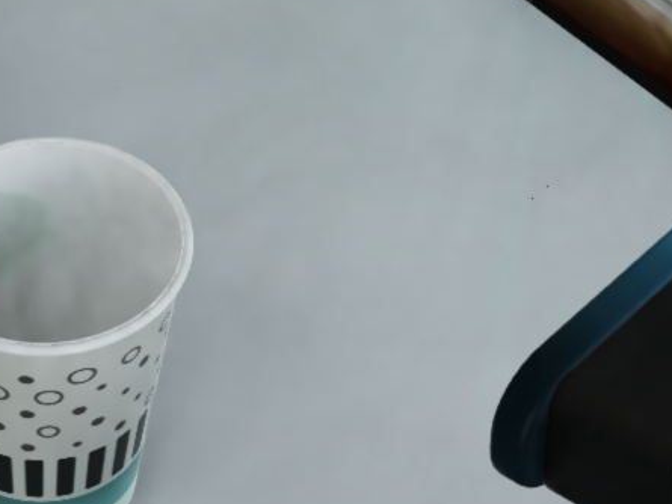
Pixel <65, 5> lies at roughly 43.0 inches from the camera.
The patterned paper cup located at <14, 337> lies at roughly 37.2 inches from the camera.
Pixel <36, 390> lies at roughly 33.8 inches from the camera.
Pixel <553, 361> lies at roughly 19.3 inches from the camera.
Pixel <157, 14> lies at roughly 43.1 inches from the camera.
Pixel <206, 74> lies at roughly 42.4 inches from the camera.
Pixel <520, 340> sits 39.6 inches from the camera.
